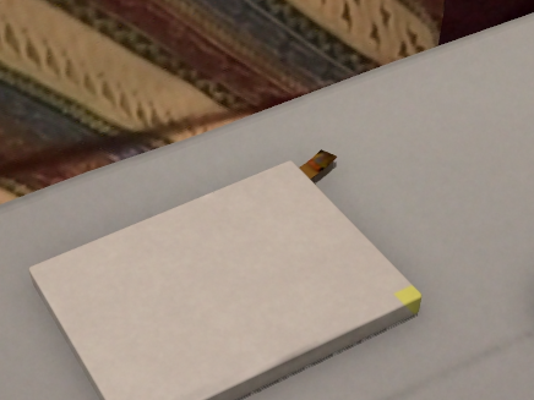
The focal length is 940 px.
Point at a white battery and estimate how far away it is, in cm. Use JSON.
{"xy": [200, 301], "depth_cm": 21.0}
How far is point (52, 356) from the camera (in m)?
0.211
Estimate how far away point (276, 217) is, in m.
0.225
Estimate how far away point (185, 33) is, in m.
0.508
